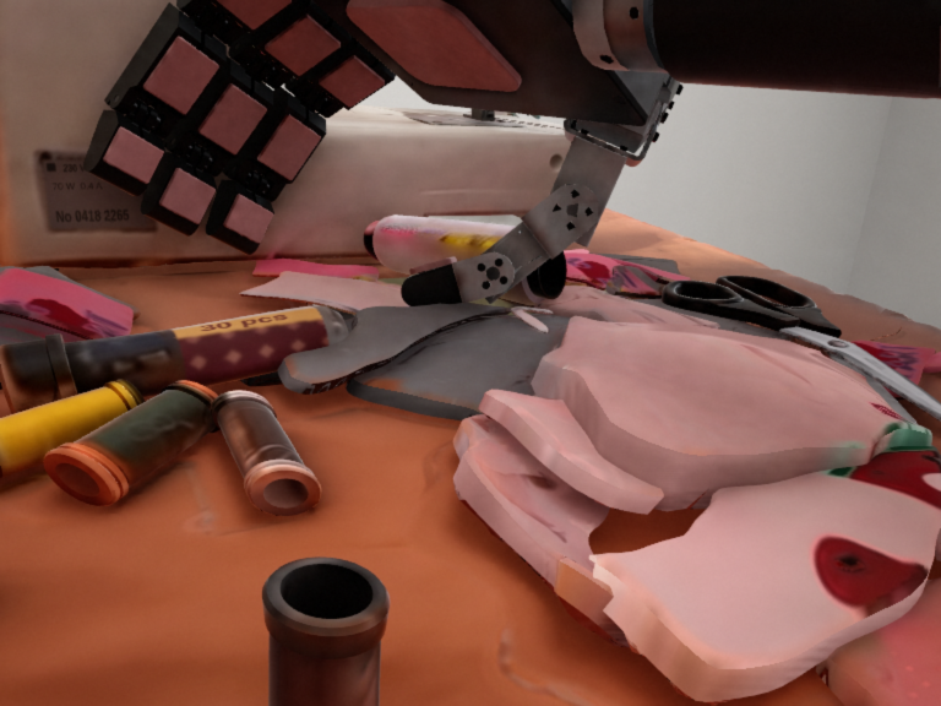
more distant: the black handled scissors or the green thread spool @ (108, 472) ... the black handled scissors
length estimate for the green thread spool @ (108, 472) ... 0.054 m
